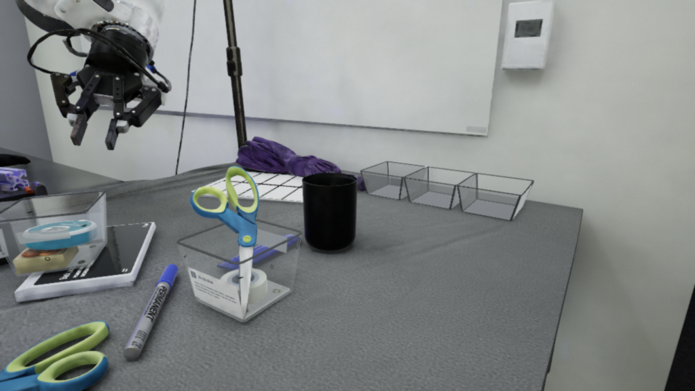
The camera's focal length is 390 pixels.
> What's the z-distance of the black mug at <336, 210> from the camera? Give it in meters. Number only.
0.555
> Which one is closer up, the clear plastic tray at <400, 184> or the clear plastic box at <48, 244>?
clear plastic box
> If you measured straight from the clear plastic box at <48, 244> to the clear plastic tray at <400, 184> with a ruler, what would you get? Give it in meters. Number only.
0.585
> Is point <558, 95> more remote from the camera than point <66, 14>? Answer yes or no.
Yes.
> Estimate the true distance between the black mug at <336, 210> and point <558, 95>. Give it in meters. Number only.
0.527
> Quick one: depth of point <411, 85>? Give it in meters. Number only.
0.933
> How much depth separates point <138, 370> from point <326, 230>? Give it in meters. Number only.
0.218
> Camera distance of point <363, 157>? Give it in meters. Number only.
1.059
